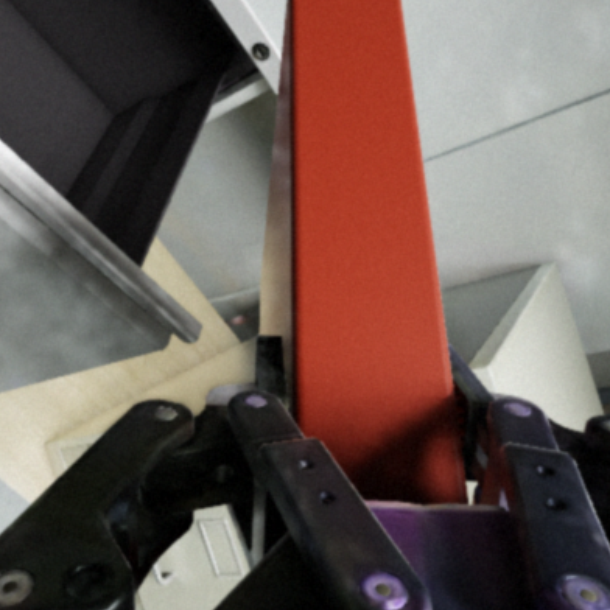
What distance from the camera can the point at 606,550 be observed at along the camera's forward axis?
0.087m

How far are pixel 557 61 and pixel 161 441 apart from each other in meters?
1.050

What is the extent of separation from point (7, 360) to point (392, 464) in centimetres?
47.1

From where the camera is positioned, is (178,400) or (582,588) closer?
(582,588)

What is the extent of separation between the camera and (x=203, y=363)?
140.4cm

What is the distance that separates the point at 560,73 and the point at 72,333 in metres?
0.892

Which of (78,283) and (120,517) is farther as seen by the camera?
(78,283)

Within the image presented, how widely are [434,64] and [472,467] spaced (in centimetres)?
99.7

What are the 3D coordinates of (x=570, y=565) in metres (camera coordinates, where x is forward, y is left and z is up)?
(0.084, -0.035, -0.035)

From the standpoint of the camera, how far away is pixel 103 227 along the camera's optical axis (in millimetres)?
607

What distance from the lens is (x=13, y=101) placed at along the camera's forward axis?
68.1cm

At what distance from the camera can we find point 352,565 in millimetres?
80

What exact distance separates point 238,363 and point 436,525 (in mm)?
1131

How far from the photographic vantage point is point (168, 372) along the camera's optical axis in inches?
51.57

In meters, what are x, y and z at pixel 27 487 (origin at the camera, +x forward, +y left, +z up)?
(0.970, 0.465, -0.305)

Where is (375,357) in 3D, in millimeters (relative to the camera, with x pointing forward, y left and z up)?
(149, -17, -13)

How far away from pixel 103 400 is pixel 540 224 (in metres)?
0.919

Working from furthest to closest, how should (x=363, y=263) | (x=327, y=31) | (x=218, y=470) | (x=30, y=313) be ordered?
(x=30, y=313) > (x=327, y=31) > (x=363, y=263) > (x=218, y=470)

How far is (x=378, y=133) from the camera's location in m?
0.179

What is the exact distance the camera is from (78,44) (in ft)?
2.437

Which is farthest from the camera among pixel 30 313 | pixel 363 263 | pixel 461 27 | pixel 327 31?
pixel 461 27

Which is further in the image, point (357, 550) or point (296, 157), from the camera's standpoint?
point (296, 157)

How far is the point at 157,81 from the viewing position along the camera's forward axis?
0.772m
